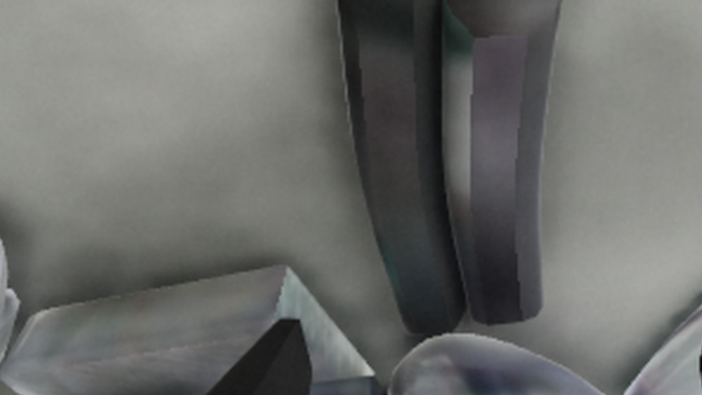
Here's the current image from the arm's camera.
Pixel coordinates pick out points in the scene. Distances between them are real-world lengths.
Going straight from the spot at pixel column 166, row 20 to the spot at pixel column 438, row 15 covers 54 millimetres.
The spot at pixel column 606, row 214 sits 154 millimetres from the camera.
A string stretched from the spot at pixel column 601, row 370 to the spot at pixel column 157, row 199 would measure 142 millimetres.
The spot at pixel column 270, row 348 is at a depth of 99 millimetres.
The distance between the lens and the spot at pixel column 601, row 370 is 208 millimetres.
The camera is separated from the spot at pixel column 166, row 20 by 131 millimetres.
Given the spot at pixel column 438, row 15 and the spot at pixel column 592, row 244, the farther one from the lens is the spot at pixel column 592, row 244.
